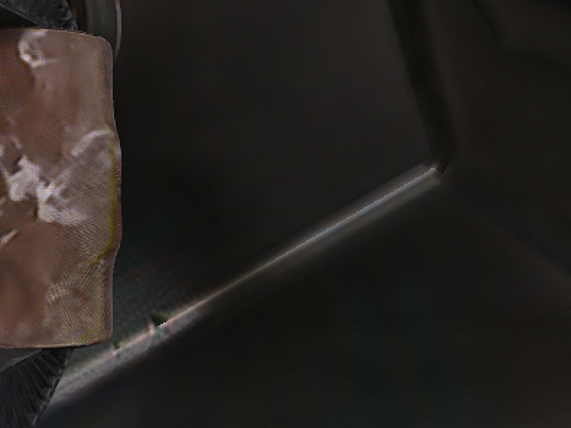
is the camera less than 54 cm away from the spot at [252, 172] yep
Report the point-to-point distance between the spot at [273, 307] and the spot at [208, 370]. The distance separating the spot at [273, 307] and the spot at [208, 370] is roughly 4.4 cm.
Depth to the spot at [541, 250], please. The estimated depth of the spot at [541, 250] from the camera is 30.1 cm.
